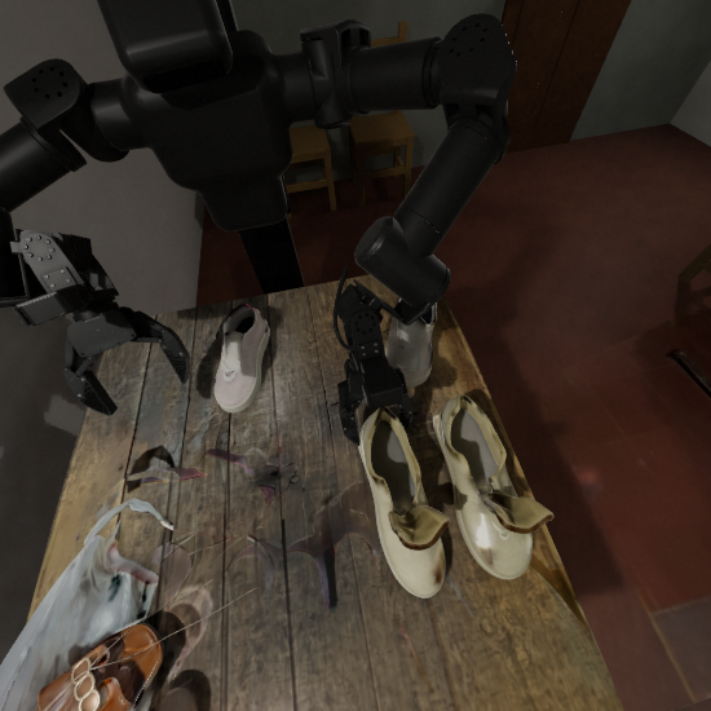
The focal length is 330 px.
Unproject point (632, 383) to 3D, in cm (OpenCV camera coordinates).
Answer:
(136.3, 13.9, 161.6)

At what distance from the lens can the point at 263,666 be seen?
0.47m

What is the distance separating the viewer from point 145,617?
0.49m

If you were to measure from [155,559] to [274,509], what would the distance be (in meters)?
0.21

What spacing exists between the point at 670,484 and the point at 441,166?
5.595 ft

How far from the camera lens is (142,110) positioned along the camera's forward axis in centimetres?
53.2

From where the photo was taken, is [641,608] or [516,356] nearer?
[641,608]

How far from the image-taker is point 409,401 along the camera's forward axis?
554mm

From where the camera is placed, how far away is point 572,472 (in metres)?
1.41

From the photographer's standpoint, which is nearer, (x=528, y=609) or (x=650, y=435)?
(x=528, y=609)

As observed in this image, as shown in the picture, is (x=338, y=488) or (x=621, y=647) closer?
(x=338, y=488)

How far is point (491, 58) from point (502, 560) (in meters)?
0.65

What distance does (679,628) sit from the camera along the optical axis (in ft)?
3.65

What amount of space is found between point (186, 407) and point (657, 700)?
1653 mm

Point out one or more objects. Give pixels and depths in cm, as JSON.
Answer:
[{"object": "beige sneaker", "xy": [423, 544], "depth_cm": 39.5}, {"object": "brown sandal", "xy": [114, 678], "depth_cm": 42.4}, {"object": "white plastic bag", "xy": [49, 643], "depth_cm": 43.9}]

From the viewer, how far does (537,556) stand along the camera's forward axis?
522mm

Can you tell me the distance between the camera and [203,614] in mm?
504

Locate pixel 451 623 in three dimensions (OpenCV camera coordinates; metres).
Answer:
(0.142, 0.396, 0.482)
